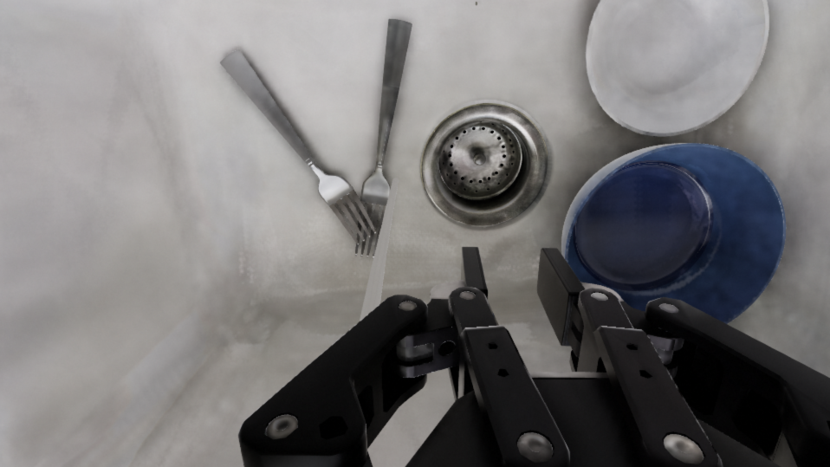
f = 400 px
Say whether I should move up or down, in my camera's view, to point at the white dish seen at <698, 27>.
1. up
2. down
=> 1.
Say whether I should move up or down, in my camera's view, to point at the point at <178, 95>.
1. up
2. down
=> 1.
Say whether I should move up or down, in my camera's view, to point at the point at <111, 81>.
1. up
2. down
=> 1.
